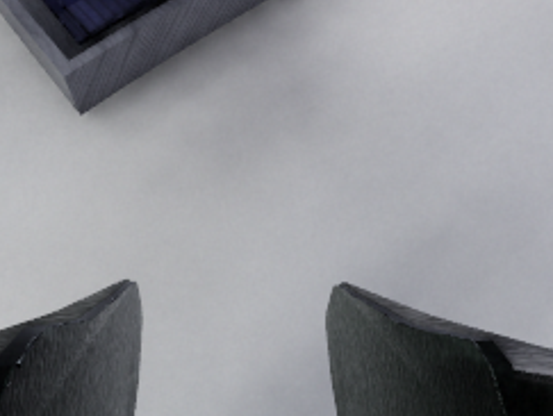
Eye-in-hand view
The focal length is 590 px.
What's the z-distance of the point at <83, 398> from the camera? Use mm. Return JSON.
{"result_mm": 69}
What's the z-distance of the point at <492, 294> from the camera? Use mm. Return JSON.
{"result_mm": 300}
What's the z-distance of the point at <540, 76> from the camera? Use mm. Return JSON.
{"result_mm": 365}
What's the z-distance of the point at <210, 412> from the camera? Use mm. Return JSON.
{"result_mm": 269}
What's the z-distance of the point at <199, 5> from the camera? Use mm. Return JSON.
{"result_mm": 335}
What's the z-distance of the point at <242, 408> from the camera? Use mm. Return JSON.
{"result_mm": 271}
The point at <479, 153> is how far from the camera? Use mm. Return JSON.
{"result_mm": 336}
